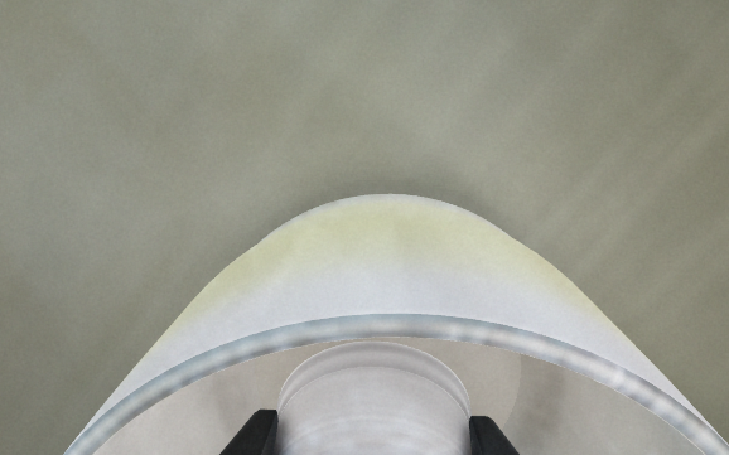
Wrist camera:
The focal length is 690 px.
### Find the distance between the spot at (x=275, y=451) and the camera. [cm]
That's 9.9cm.

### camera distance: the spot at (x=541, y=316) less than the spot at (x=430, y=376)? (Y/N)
Y

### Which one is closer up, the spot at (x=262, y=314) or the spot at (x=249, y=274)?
The spot at (x=262, y=314) is closest.

